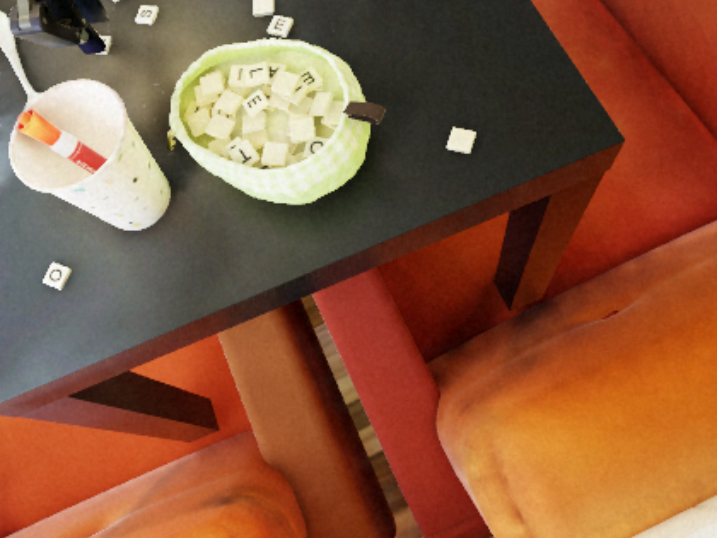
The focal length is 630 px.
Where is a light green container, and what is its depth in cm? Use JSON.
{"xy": [323, 166], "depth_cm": 45.5}
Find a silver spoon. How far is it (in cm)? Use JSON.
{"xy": [0, 35], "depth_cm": 63.9}
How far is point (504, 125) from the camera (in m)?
0.495
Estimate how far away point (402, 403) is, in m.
0.671
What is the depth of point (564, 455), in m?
0.448
